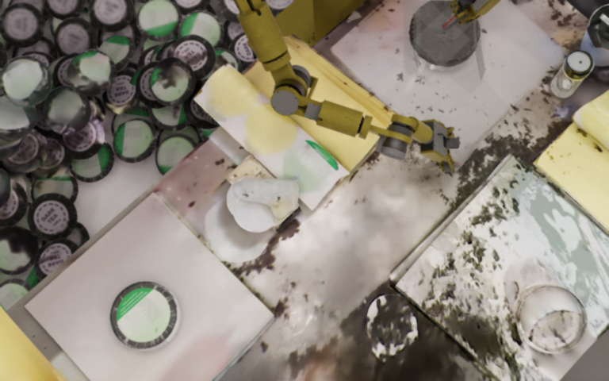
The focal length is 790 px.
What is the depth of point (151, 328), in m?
2.168
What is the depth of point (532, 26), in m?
2.431
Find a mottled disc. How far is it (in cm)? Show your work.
Location: (388, 317)
Edge pixels: (392, 294), (392, 348)
Apparent span = 348 - 294 = 54 px
True span ≈ 14.8 cm
Depth = focal length * true span / apparent span = 790 * 14.8 / 54 = 216.5 cm
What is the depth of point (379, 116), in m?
2.336
